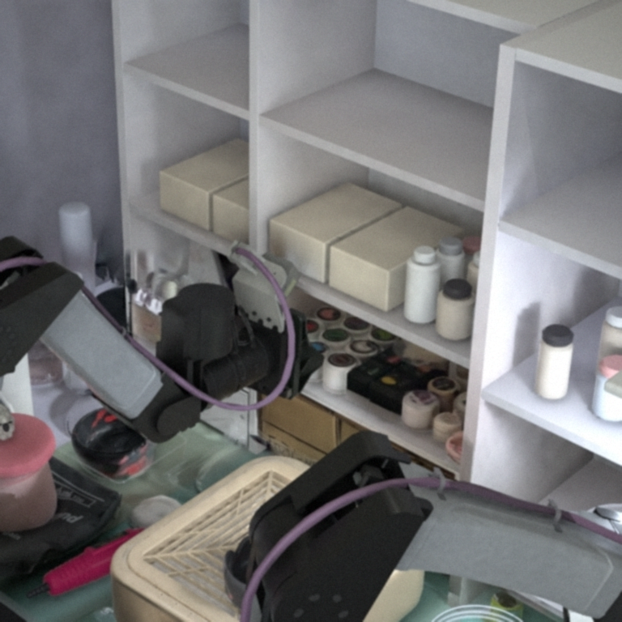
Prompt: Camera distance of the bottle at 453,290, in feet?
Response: 4.8

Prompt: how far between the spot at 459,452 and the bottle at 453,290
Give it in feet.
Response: 0.6

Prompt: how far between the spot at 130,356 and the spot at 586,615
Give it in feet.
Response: 1.8

